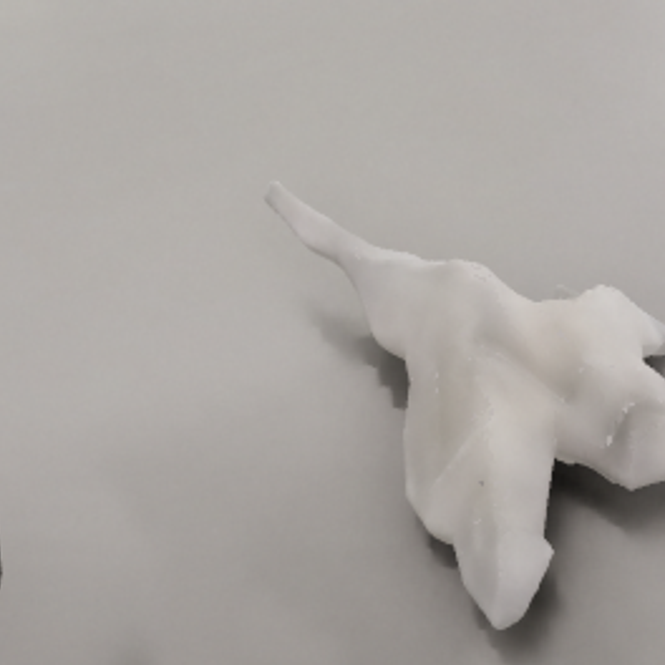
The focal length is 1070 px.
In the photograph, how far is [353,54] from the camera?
0.239 m

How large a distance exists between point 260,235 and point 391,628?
82mm

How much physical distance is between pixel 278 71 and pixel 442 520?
0.450ft

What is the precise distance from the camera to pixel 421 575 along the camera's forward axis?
136 millimetres

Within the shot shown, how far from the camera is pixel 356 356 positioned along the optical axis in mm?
165

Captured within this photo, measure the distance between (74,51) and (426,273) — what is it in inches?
6.13

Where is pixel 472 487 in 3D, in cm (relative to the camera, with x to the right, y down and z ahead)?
(1.6, 1.7, 12.7)

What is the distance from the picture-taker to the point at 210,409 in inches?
6.35

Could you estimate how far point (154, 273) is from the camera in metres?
0.187

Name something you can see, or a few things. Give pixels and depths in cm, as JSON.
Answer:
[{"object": "crumpled white paper", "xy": [505, 363], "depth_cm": 13.0}]

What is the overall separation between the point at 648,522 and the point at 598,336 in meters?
0.024

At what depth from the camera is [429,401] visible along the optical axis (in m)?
0.134

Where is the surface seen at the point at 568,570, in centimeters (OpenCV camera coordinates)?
(2.8, 2.8, 13.3)

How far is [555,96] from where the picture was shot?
215 mm

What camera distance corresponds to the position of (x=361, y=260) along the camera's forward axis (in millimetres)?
140
